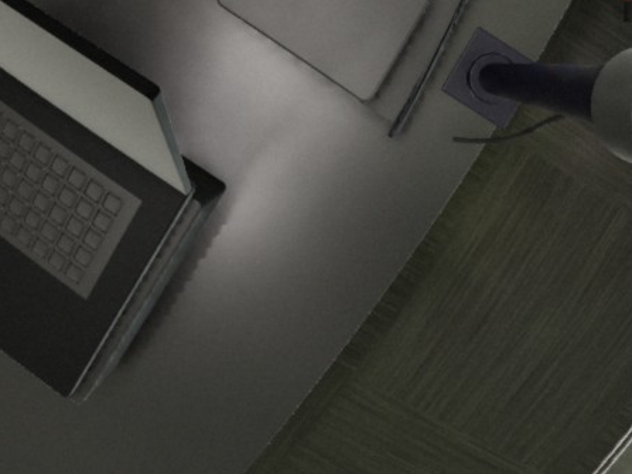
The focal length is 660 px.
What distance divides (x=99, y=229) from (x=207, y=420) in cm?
27.5

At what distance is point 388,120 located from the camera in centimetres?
60.3

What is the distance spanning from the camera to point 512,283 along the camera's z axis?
1355 mm

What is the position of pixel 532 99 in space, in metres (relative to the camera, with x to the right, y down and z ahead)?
(0.134, -0.080, 0.382)

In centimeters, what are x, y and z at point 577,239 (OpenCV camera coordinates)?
(55.2, 2.0, 132.0)

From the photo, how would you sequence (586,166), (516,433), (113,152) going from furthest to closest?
(516,433)
(586,166)
(113,152)

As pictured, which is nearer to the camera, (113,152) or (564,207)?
(113,152)

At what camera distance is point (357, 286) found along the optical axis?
0.647 metres

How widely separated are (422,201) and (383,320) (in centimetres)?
80.9

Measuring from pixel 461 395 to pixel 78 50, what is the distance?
4.325 feet

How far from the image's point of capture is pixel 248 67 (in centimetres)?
60.3

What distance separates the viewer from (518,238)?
133.0 cm

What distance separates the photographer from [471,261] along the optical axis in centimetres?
135.0

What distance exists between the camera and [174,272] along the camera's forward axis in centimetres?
66.3

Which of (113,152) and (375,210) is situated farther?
(375,210)

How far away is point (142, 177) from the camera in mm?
522

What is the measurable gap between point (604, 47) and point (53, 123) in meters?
1.109

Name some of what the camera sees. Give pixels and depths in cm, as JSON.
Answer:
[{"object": "laptop", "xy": [19, 224], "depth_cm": 54.5}]
